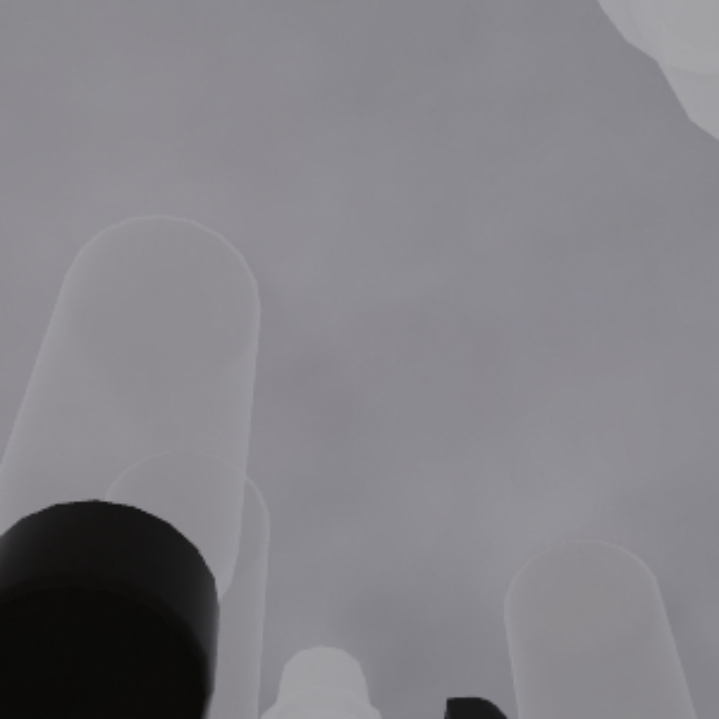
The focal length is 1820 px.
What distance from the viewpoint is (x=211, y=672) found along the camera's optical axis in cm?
13.3

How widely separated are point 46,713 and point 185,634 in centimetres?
1.2

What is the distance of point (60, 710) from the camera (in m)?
0.13

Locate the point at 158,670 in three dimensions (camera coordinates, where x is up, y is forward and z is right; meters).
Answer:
(-0.022, 0.131, -0.014)

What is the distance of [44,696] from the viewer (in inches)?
5.21

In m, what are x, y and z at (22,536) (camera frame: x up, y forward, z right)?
(-0.013, 0.136, -0.025)

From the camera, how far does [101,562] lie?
130mm

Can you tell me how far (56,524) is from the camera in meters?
0.14

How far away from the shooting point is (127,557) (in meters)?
0.13

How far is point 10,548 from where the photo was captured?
135 mm

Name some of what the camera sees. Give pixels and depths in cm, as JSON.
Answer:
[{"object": "clear bottle", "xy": [598, 670], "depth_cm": 18.4}, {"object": "black capped vial", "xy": [139, 376], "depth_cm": 15.5}]

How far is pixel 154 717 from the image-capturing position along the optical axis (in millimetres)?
133

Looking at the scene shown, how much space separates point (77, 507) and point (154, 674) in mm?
14
